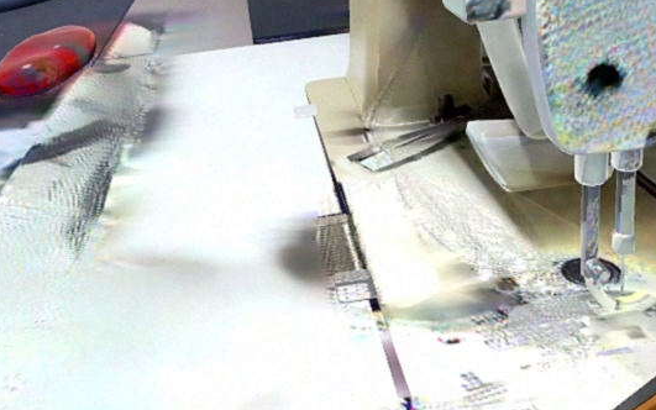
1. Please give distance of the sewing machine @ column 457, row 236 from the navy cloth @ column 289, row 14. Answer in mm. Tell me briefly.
I'd say 609 mm.
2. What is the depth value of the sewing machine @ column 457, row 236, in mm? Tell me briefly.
It's about 425 mm away.
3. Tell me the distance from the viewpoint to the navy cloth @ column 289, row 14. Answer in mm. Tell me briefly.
Close to 961 mm.
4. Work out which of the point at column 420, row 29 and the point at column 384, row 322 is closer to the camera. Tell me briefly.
The point at column 384, row 322, I think.
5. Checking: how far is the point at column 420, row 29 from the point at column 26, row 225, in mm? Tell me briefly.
They're about 308 mm apart.
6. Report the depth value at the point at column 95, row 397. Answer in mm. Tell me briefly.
334 mm, roughly.
